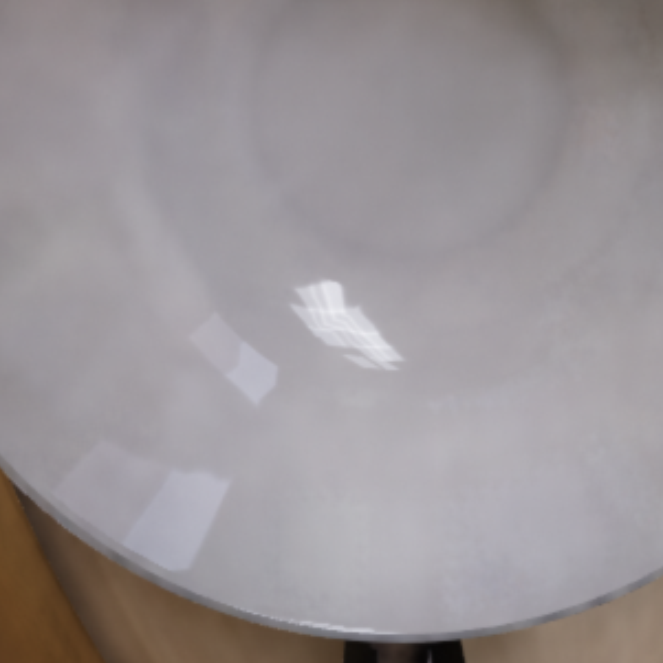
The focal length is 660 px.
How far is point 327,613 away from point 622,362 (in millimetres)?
59

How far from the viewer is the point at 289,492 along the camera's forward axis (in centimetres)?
9.8

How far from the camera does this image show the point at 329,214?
4.47 inches

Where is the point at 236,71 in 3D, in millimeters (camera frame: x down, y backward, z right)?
(-43, -104, -17)

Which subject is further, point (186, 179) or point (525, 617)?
point (186, 179)

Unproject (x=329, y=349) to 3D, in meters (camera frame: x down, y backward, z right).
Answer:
(0.003, -0.112, 0.000)

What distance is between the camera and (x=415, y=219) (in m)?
0.113

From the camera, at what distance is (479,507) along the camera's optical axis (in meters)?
0.097

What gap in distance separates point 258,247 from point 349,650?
87mm

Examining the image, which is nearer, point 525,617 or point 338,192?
point 525,617

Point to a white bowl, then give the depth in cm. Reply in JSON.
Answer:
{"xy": [540, 177], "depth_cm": 10.9}

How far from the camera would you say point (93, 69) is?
0.301 feet

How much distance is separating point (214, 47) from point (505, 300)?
0.066 meters

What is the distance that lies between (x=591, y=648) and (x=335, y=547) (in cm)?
10.8

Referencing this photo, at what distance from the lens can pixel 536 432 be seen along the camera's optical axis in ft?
0.333

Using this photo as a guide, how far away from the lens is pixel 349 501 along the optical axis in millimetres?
99

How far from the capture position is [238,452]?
0.100m
